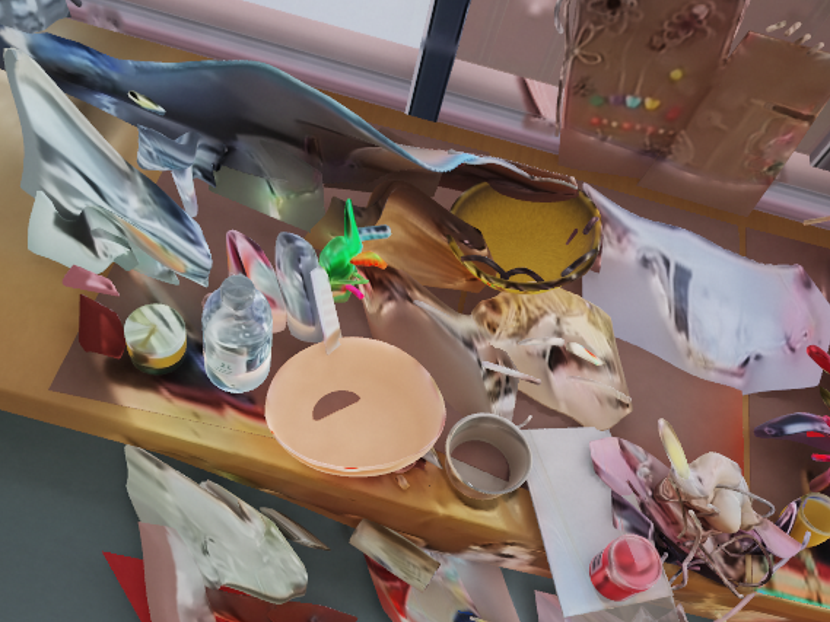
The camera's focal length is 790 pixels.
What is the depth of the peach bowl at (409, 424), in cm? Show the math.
Physical size: about 20.5 cm
Edges: (265, 406), (444, 406)
Size in pixels = 444 - 265 = 179 px
Distance = focal length * physical size / size in pixels = 790 * 20.5 / 179 = 90.5 cm
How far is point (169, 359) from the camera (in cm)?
92.4
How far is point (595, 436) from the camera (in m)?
0.959
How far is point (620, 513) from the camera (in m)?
0.902
